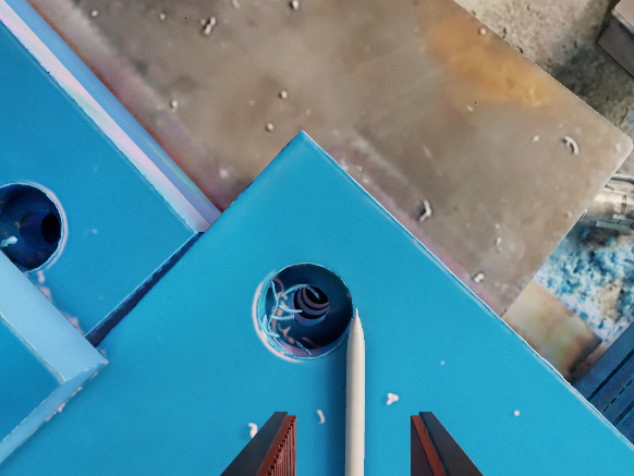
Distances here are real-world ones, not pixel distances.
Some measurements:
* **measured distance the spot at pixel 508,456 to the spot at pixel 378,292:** 9.0 cm.
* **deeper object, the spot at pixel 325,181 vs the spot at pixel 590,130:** The spot at pixel 590,130.
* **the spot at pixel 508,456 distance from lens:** 22.2 cm.
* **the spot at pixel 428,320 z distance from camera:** 22.4 cm.
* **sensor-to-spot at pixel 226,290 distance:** 23.0 cm.
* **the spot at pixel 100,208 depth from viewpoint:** 23.3 cm.
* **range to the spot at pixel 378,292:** 22.5 cm.
